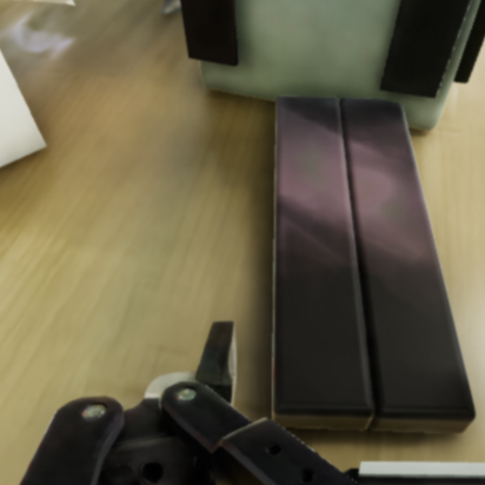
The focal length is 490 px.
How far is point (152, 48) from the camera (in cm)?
30.5
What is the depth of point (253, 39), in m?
0.243
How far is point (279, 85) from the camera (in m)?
0.259
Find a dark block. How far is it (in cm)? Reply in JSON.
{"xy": [394, 312], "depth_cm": 17.3}
